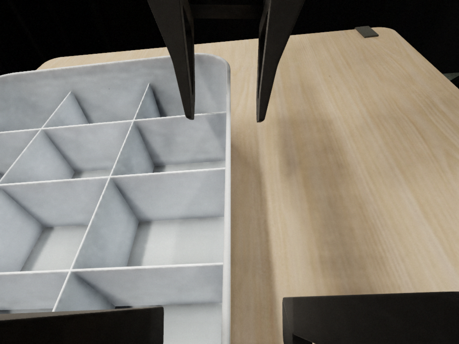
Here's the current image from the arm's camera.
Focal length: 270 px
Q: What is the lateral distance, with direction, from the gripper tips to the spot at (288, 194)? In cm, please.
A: Maybe 5.1cm right.
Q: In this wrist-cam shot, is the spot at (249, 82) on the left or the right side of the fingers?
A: Looks like right.
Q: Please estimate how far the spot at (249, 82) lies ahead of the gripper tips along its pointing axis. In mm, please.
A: 252mm from the fingertips.
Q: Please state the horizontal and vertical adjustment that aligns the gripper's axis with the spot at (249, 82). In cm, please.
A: The gripper should go 2.9cm right and 19.0cm up.
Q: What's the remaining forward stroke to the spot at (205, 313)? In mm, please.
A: Around 67mm forward.
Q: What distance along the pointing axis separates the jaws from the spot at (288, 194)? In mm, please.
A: 126mm forward.
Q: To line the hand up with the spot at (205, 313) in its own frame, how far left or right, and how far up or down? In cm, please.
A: Move the gripper 1.2cm left and 2.6cm down.
